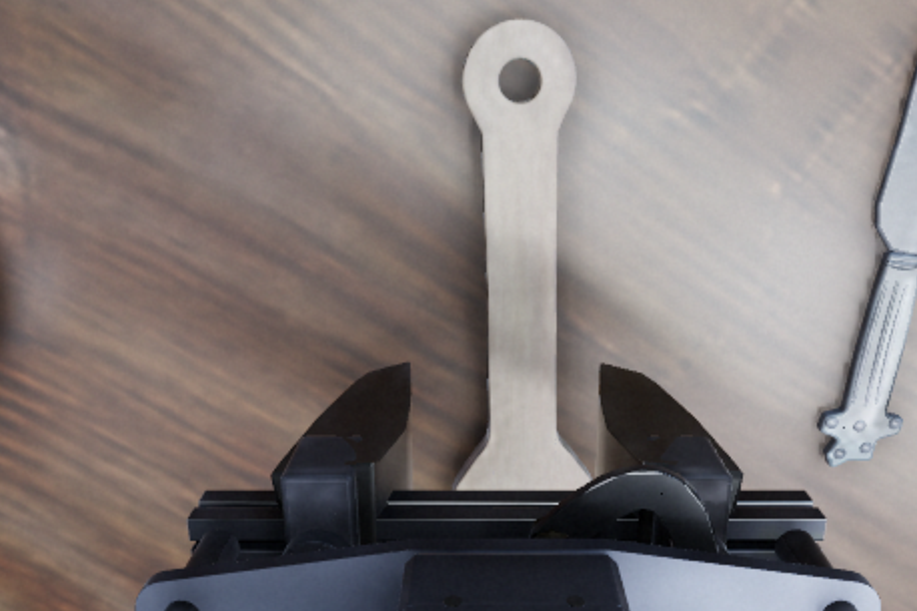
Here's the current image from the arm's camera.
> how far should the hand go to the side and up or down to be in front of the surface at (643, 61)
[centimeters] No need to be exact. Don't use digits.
three centimetres to the right, seven centimetres up
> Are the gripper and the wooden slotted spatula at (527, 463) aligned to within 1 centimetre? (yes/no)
no
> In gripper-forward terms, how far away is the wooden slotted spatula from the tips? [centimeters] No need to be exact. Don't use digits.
three centimetres
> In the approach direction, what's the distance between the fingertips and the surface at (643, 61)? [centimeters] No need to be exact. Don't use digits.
four centimetres
